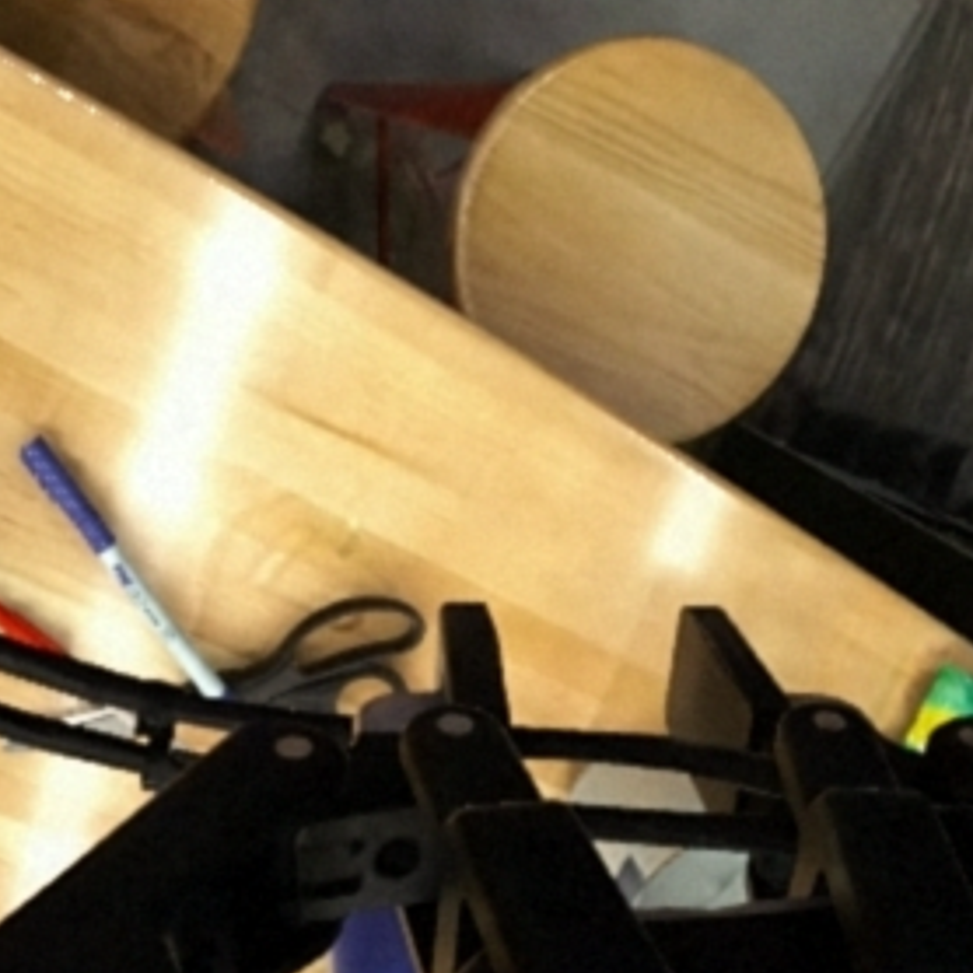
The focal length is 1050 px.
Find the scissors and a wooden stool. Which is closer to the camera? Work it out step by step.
Scissors: at (334, 673), depth: about 45.7 cm
Wooden stool: at (677, 197), depth: about 77.9 cm
Depths: 45.7 < 77.9
Closer: scissors
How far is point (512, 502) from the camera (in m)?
0.462
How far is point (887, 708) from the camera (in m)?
0.559
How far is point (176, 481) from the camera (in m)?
0.424
